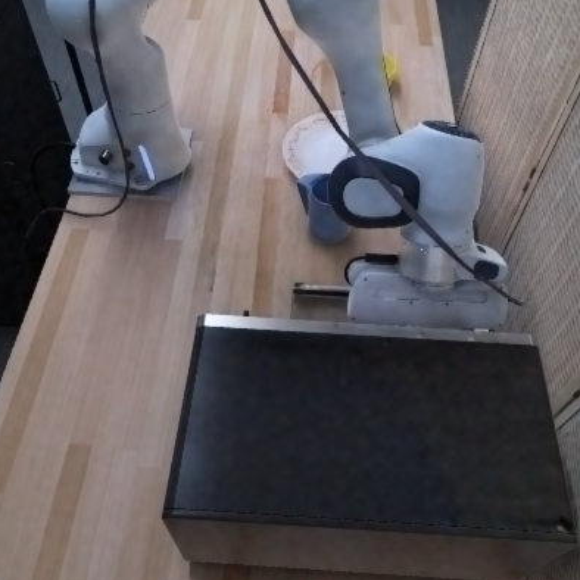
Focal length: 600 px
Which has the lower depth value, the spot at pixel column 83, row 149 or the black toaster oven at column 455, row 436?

black toaster oven at column 455, row 436

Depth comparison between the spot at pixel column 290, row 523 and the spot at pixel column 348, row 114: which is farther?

spot at pixel column 348, row 114

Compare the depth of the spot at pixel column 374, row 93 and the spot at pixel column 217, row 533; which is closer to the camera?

spot at pixel column 217, row 533

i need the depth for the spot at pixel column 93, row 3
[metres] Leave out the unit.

0.787

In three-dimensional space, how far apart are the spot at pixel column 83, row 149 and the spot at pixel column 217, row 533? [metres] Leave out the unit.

0.774

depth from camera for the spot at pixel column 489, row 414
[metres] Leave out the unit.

0.649

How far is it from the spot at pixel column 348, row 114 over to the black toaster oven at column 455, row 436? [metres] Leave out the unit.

0.427

